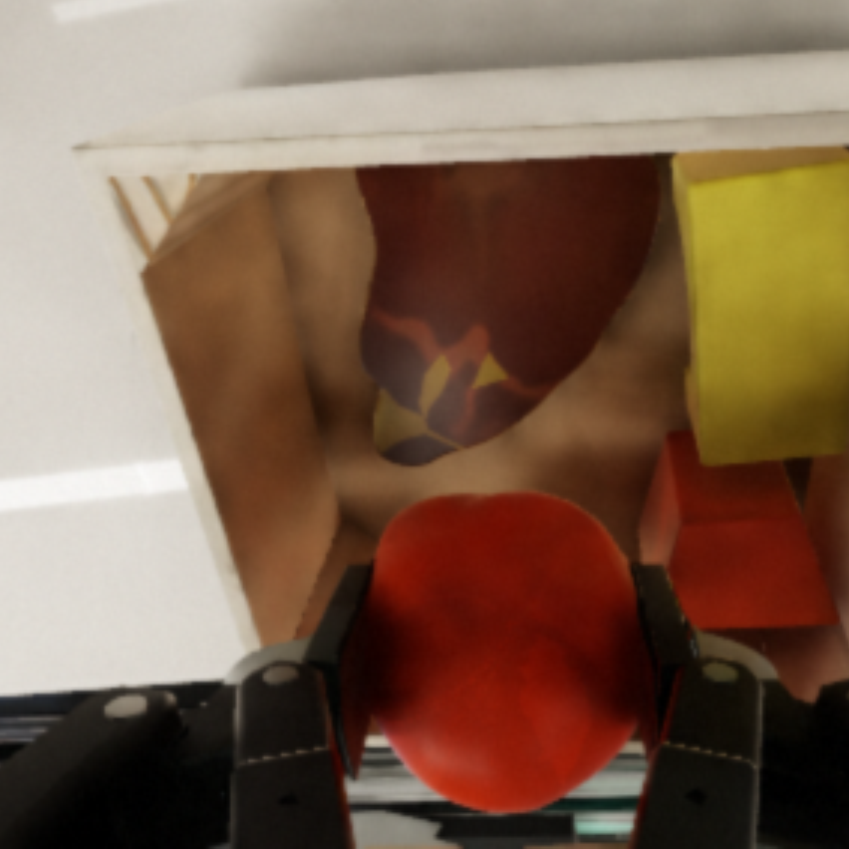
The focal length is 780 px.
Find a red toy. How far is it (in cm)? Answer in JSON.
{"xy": [503, 724], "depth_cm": 12.5}
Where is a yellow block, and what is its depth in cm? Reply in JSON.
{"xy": [742, 246], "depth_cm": 14.0}
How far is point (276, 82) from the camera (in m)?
0.16
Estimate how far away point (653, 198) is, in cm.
15.5
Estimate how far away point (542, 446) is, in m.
0.20
